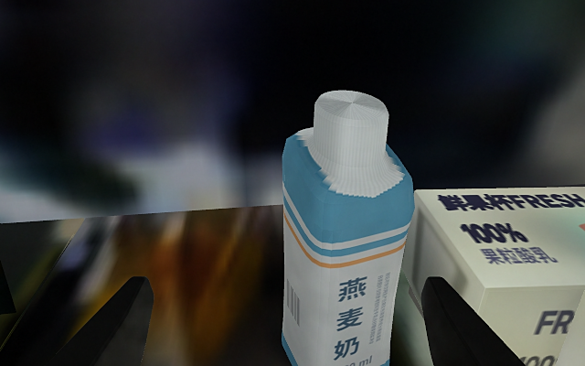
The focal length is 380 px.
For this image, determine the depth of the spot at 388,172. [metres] 0.16 metres
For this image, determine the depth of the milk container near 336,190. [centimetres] 15 centimetres
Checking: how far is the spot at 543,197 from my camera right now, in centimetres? 19 centimetres
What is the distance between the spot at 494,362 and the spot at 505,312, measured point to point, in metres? 0.07 metres
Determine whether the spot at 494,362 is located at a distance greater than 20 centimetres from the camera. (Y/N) N
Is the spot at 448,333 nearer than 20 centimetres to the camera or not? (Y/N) Y
